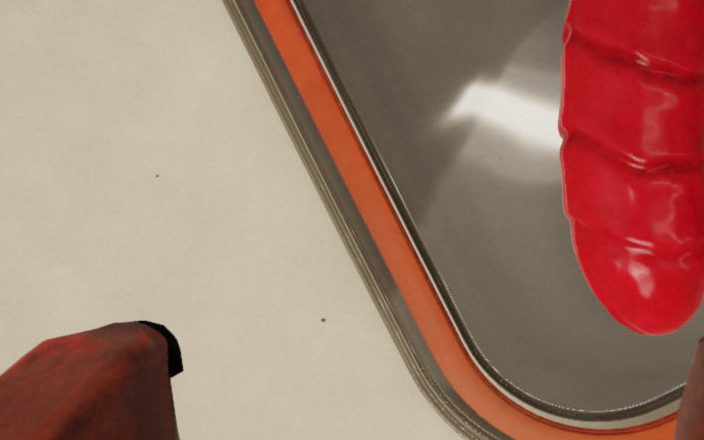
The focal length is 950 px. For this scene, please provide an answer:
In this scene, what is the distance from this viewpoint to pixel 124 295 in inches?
7.97

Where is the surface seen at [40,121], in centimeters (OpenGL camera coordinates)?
(-6.5, 2.0, -20.6)

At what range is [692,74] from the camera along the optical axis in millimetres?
163

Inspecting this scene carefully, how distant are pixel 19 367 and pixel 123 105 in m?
0.139

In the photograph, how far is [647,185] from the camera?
0.529ft

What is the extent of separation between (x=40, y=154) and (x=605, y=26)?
11.8 cm

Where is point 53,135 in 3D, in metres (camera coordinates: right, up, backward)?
(-0.062, 0.018, -0.205)

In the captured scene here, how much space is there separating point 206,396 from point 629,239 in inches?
3.66

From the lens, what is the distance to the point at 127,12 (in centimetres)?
20.5

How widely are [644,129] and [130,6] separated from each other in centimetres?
11.0

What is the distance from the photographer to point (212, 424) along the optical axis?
199 mm

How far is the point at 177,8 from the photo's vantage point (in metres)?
0.204

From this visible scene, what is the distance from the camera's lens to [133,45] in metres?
0.204

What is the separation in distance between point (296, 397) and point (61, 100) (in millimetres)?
79

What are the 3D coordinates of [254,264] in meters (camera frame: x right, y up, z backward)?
(-0.020, -0.009, -0.200)

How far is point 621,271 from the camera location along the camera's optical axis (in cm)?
16.6

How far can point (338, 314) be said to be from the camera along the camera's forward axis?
0.647 ft
